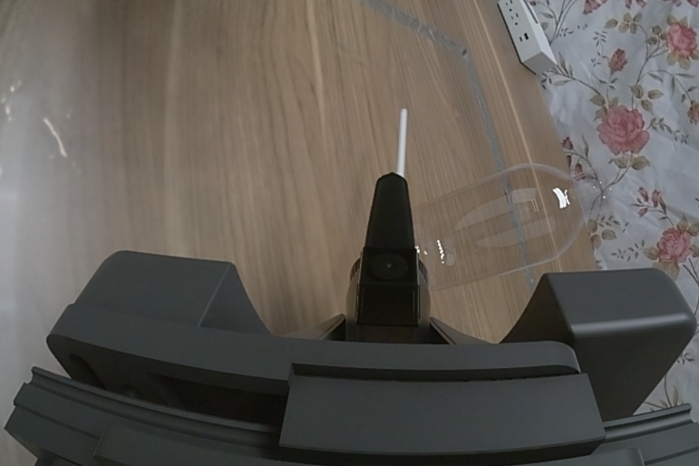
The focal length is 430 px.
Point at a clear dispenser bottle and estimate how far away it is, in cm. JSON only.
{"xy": [508, 220], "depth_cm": 22.6}
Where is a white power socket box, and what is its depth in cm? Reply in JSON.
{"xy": [540, 53], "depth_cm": 64.9}
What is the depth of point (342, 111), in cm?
29.9
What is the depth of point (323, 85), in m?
0.293
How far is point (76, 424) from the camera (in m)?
0.033
